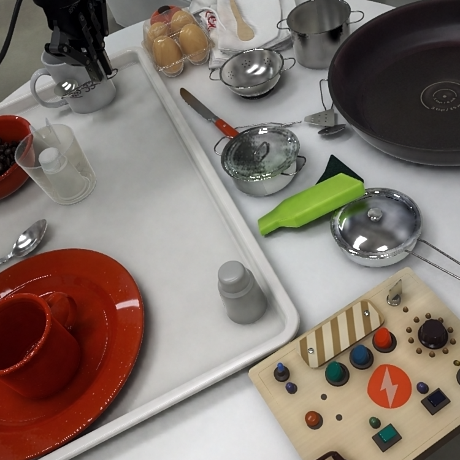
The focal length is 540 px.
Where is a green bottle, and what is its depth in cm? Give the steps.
Location: (304, 208)
Endpoints: (258, 229), (359, 180)
Apparent span = √((359 − 258)² + (229 − 180)²) = 112 px
Actual span ≈ 13.0 cm
Distance = focal length × actual span / apparent span = 540 × 13.0 / 112 = 62.7 cm
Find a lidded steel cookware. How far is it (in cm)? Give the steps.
Location: (369, 228)
Endpoints: (342, 246), (412, 201)
Apparent span = √((412 − 342)² + (246 − 201)²) = 83 px
Actual span ≈ 9.5 cm
Distance = focal length × actual span / apparent span = 540 × 9.5 / 83 = 61.8 cm
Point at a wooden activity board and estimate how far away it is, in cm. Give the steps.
Location: (375, 361)
Endpoints: (334, 313), (428, 456)
Apparent span = √((428 − 334)² + (456 − 313)²) = 171 px
Actual span ≈ 15.1 cm
Distance = focal length × actual span / apparent span = 540 × 15.1 / 171 = 47.7 cm
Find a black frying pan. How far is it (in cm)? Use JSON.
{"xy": [459, 91], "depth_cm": 73.1}
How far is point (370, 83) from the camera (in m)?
0.78
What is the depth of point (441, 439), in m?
0.46
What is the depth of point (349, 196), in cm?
61.3
